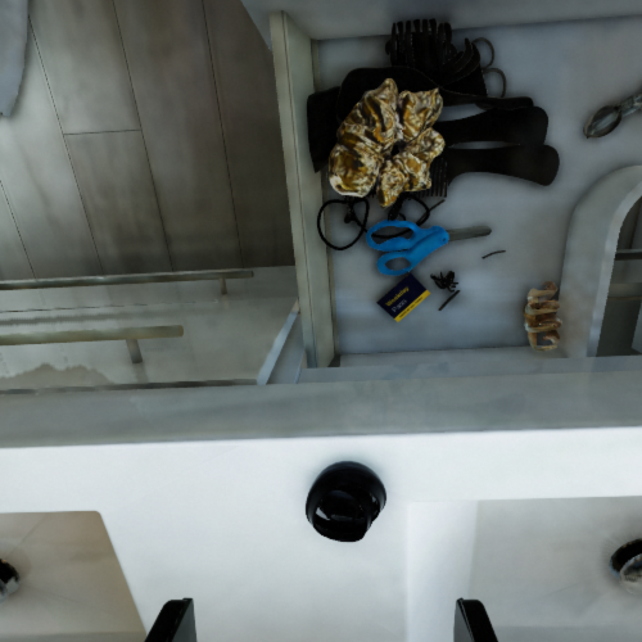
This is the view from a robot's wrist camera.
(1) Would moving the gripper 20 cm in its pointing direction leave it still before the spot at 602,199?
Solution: Yes
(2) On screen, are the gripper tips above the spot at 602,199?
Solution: No.
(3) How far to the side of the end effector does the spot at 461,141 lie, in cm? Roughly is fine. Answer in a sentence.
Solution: With respect to the gripper tips, the lateral displacement of the spot at 461,141 is 12 cm to the right.
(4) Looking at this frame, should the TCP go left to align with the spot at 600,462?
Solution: No
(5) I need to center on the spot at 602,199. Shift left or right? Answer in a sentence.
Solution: To grasp the spot at 602,199, the jaws have to slide right.
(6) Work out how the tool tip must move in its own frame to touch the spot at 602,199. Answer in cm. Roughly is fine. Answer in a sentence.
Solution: Using the gripper's own axes, the move from the fingertips to the spot at 602,199 is 25 cm to the right, 15 cm up and 30 cm forward.
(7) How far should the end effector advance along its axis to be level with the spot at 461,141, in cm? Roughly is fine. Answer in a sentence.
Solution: Along the gripper's pointing direction, the spot at 461,141 lies ahead of the fingertips by 33 cm.
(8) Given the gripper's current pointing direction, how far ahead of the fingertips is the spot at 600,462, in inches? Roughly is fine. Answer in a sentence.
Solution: The spot at 600,462 lies ahead of the gripper tips, along the gripper axis, by 4 in.
